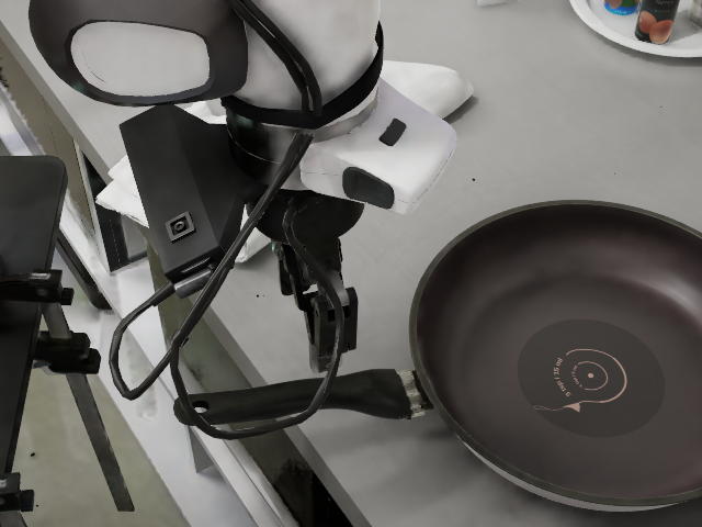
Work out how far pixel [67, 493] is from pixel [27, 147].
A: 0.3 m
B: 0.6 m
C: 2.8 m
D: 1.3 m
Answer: B
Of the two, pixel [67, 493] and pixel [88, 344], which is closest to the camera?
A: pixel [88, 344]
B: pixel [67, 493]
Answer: A
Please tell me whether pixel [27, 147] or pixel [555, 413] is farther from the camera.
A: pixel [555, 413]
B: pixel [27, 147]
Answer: B
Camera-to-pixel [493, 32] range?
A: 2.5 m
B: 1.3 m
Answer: B
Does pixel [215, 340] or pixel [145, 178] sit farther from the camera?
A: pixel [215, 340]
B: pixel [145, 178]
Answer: A
